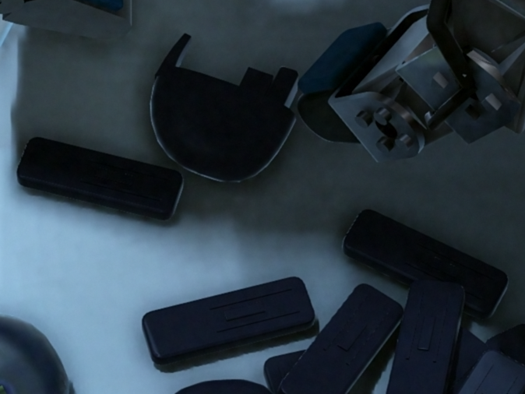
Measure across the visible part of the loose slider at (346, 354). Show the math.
Physical size ≈ 1.4 cm
Edge pixels: (319, 333), (365, 369)
Size in the image = √((365 - 319)² + (369 - 333)²) = 58 px
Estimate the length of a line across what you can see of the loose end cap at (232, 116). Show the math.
Physical size ≈ 3.7 cm
Edge pixels: (152, 90), (288, 135)
Size in the image = √((288 - 152)² + (135 - 90)²) = 143 px
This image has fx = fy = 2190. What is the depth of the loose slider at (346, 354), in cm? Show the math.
Distance from the camera = focal length · physical size / size in the image = 2190 · 1.4 / 58 = 52.9 cm
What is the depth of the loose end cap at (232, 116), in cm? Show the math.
Distance from the camera = focal length · physical size / size in the image = 2190 · 3.7 / 143 = 56.7 cm
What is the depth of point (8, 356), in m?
0.515
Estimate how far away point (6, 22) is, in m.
0.585
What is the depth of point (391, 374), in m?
0.521
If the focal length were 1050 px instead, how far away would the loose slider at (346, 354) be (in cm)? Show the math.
Distance from the camera = focal length · physical size / size in the image = 1050 · 1.4 / 58 = 25.3 cm
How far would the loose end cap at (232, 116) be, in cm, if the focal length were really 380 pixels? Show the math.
Distance from the camera = focal length · physical size / size in the image = 380 · 3.7 / 143 = 9.8 cm
